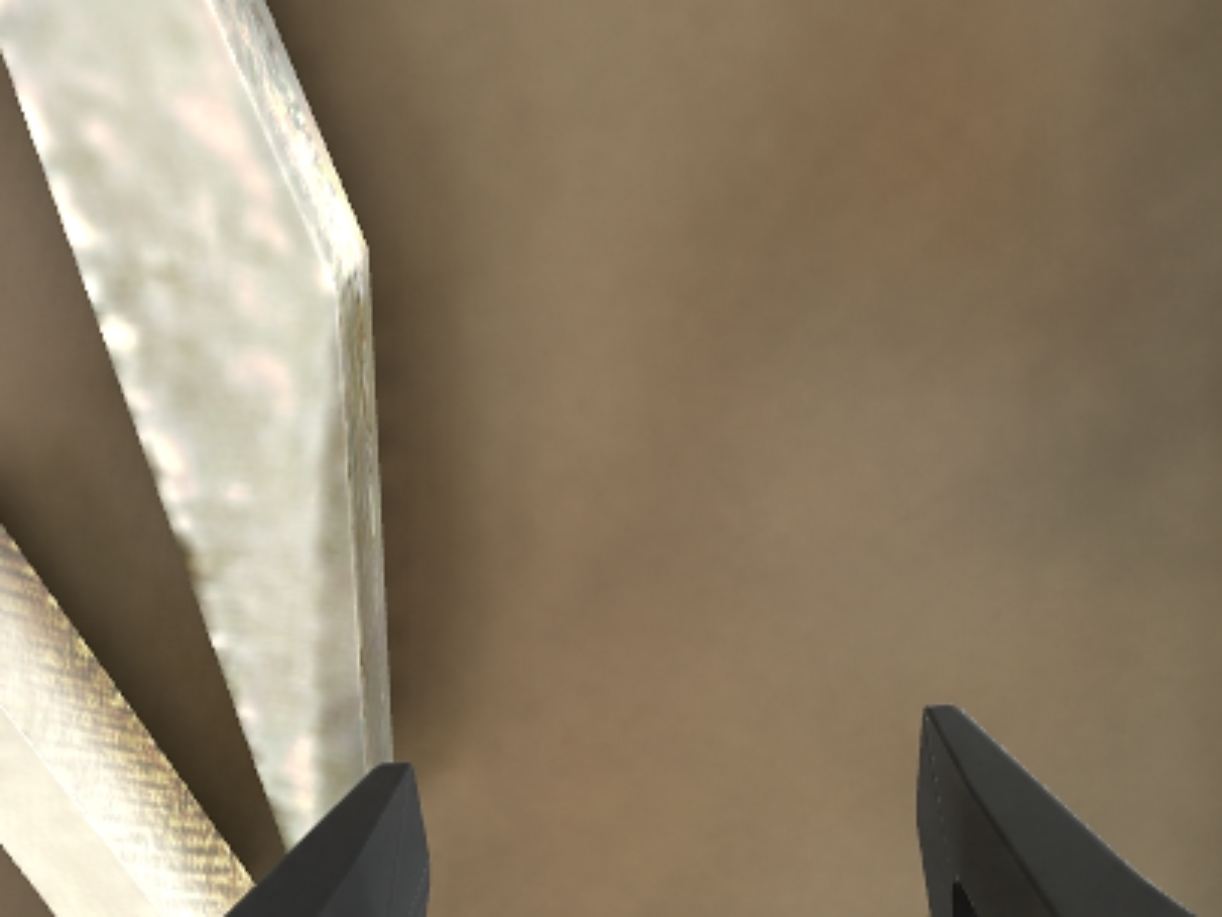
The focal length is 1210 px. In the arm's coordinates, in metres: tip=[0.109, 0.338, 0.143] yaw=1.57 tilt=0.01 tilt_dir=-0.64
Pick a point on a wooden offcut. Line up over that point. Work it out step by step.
Wooden offcut: at (161, 110)
Spot straight below the gripper: (674, 502)
Gap right in the image: about -0.047 m
Gap up in the image: about 0.054 m
Image right, in the arm's axes = (cos(yaw), sin(yaw)) = (cos(1.57), sin(1.57)) = (0.001, 1.000)
Image up, in the arm's axes = (-sin(yaw), cos(yaw)) = (-1.000, 0.001)
Move = gap right * image right + gap up * image up = -0.047 * (0.001, 1.000) + 0.054 * (-1.000, 0.001) = (-0.054, -0.047) m
New position = tip + move = (0.109, 0.338) + (-0.054, -0.047) = (0.055, 0.291) m
Distance to move = sqrt((-0.054)^2 + (-0.047)^2) = 0.072 m
Lined up before moving (within 0.02 m)? 0.072 >= 0.02, so no
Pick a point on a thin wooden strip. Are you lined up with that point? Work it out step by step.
Thin wooden strip: at (7, 746)
Spot straight below the gripper: (674, 502)
Gap right in the image: about -0.080 m
Gap up in the image: about -0.020 m
Image right, in the arm's axes = (cos(yaw), sin(yaw)) = (cos(1.57), sin(1.57)) = (0.001, 1.000)
Image up, in the arm's axes = (-sin(yaw), cos(yaw)) = (-1.000, 0.001)
Move = gap right * image right + gap up * image up = -0.080 * (0.001, 1.000) + (-0.020) * (-1.000, 0.001) = (0.020, -0.080) m
New position = tip + move = (0.109, 0.338) + (0.020, -0.080) = (0.129, 0.258) m
Distance to move = sqrt(0.020^2 + (-0.080)^2) = 0.082 m
Lined up (within 0.02 m)? 0.082 >= 0.02, so no
